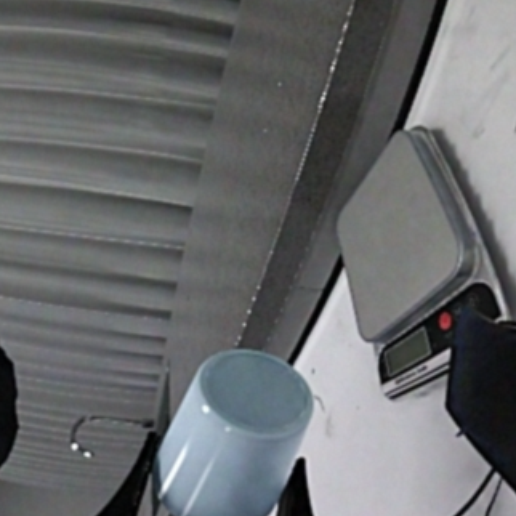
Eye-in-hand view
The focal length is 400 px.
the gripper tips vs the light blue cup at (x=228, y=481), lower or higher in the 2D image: higher
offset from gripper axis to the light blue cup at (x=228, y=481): 0.000 m left / 0.077 m down
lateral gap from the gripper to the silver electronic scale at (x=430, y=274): 0.140 m right
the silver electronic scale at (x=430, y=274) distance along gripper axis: 0.173 m
